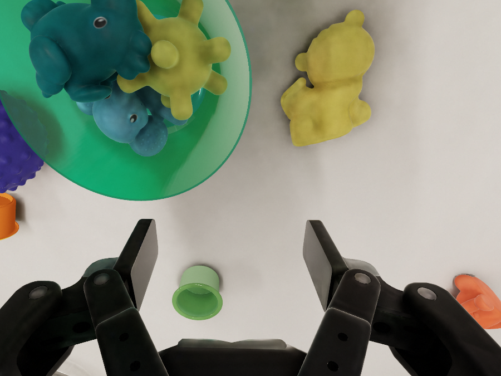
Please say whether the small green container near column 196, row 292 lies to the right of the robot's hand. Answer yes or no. No.
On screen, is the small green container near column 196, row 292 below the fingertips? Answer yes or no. Yes.
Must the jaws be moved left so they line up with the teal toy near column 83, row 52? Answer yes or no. Yes.
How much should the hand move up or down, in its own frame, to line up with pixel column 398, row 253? Down by 123mm.
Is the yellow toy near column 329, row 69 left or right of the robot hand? Right.
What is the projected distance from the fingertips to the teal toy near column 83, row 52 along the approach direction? 42mm.
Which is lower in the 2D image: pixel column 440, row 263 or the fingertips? Pixel column 440, row 263.
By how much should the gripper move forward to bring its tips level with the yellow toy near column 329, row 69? 96mm.
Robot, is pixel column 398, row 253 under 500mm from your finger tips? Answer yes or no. Yes.
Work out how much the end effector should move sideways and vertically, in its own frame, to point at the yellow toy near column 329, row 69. Right by 73mm, then up by 70mm.
